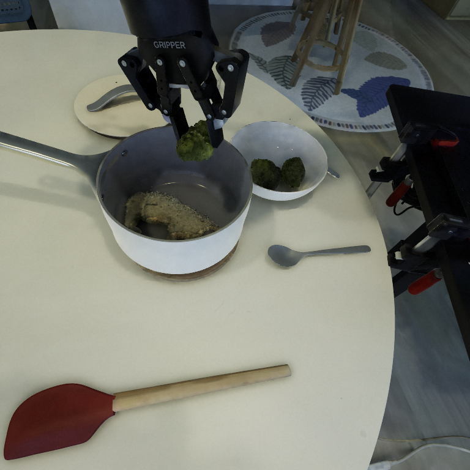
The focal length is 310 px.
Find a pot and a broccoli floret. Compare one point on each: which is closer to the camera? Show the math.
Pot: at (191, 181), depth ≈ 52.7 cm
Broccoli floret: at (188, 143), depth ≈ 34.6 cm
Depths: 34.6 < 52.7
Closer: broccoli floret
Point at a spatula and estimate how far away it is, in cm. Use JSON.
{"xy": [61, 422], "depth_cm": 33.2}
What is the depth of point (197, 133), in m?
0.358
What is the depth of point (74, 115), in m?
0.611
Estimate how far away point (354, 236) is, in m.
0.535
